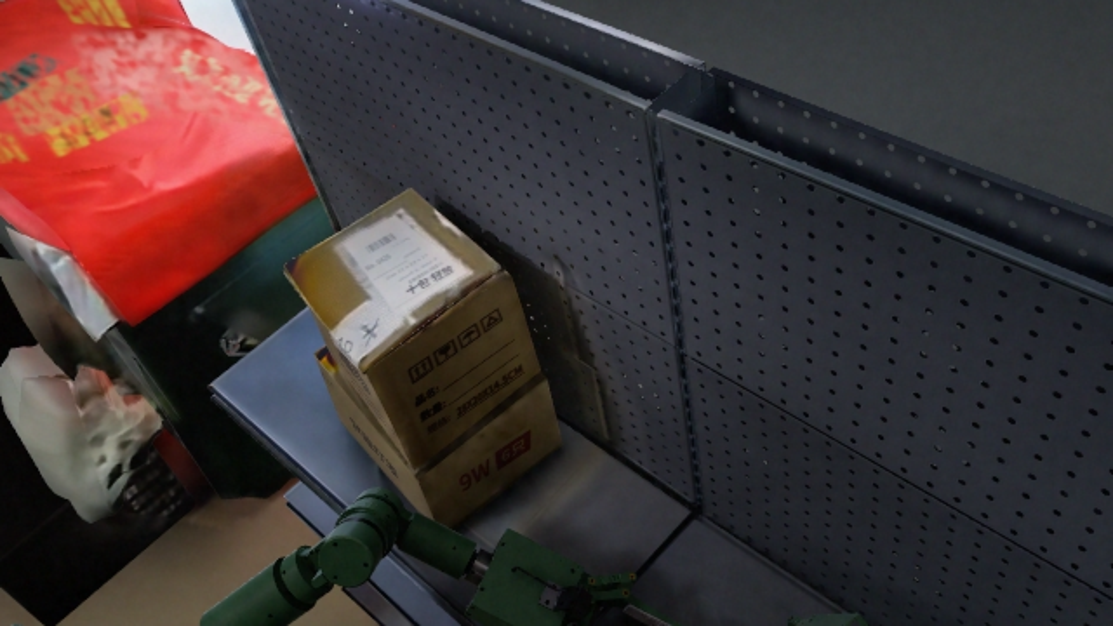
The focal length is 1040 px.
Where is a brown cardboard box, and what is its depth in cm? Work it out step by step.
Pixel: (400, 310)
Edge pixels: (353, 222), (490, 412)
Size in the image = √((490 − 353)² + (412 − 222)²) = 234 px
Physical size ≈ 26.7 cm
Depth = focal length × physical size / size in the image = 1040 × 26.7 / 234 = 118.7 cm
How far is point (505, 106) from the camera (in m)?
1.000
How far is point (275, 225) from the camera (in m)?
2.241
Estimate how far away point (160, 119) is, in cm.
236.6
